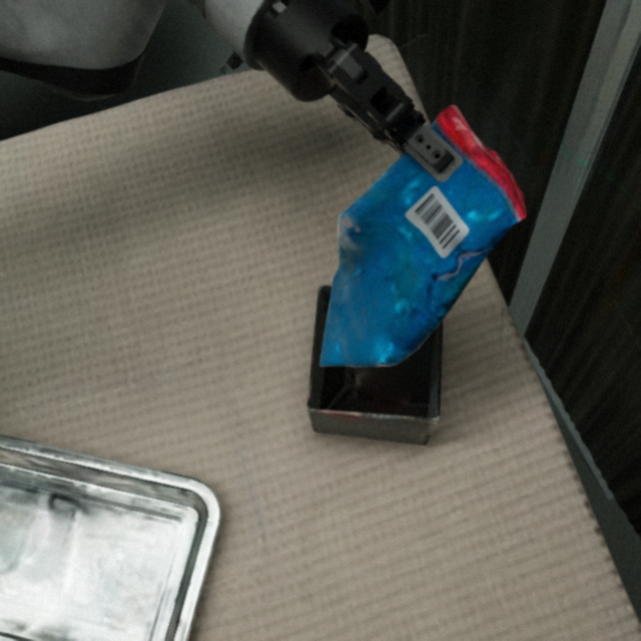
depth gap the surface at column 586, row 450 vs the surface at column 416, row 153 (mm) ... 854
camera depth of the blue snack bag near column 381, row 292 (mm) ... 567
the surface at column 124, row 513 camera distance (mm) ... 704
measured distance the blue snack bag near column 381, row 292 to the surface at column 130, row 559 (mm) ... 320
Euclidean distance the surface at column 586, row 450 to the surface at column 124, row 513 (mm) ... 941
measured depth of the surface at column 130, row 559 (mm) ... 689
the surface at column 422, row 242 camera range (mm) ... 547
